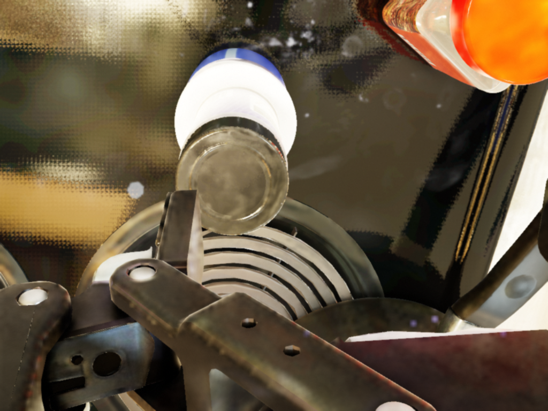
Operator: How much greater is the camera distance to point (35,139) than to point (392,337)? Tell me briefly.
Robot: 32.9 cm farther.
Operator: How much greater is the camera distance to point (521,265) than to point (247,372)? Tell me briefly.
Robot: 28.4 cm farther.
Operator: What is the true 3D distance from point (519,90) to point (392,337)? Tell me briefly.
Robot: Straight line: 36.9 cm.
